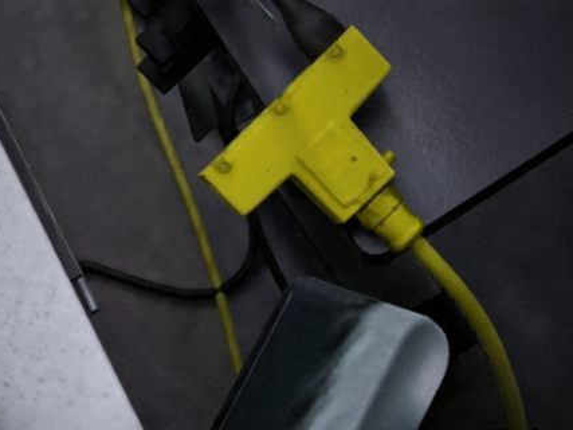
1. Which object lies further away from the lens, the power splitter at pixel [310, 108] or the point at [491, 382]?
point at [491, 382]
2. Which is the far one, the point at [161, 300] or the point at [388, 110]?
point at [161, 300]
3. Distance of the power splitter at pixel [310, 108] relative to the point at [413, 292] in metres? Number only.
0.77
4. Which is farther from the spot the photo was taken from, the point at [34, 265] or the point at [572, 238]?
point at [572, 238]
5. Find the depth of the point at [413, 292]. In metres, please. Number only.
1.86
